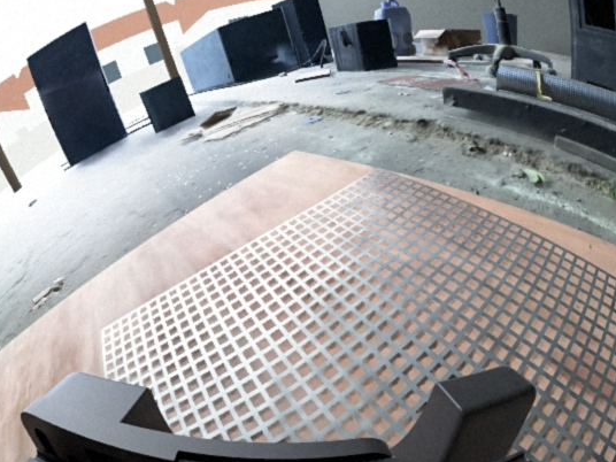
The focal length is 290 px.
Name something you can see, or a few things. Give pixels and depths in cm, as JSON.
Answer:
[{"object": "black beam", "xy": [590, 132], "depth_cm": 33.1}, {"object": "grey metal mesh sheet", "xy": [397, 326], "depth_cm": 20.7}, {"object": "small speaker cabinet", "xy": [367, 51], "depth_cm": 125.6}, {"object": "dark grey metal beam", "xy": [585, 154], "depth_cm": 34.8}, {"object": "torn scrap", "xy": [221, 117], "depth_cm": 107.6}]

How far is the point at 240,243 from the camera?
1.115 feet

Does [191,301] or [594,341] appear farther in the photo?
[191,301]

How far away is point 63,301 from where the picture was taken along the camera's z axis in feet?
1.04

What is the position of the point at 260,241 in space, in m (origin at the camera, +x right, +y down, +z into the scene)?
(-0.055, 0.013, 0.331)

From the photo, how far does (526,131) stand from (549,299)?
0.44 m

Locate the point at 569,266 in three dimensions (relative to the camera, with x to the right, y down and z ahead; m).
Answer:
(0.247, 0.034, 0.195)

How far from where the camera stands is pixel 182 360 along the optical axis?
0.722 feet

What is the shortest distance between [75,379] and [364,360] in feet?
0.62

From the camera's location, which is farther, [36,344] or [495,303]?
[36,344]

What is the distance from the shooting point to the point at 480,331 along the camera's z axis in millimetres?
182

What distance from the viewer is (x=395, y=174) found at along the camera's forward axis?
1.259 ft

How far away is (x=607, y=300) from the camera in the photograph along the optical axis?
6.03 inches

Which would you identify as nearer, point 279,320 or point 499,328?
point 499,328

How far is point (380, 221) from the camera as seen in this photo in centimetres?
31.4

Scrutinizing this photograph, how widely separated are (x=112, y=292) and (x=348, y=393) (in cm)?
31.7

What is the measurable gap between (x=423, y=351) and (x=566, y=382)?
0.12m

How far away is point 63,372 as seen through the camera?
8.46 inches
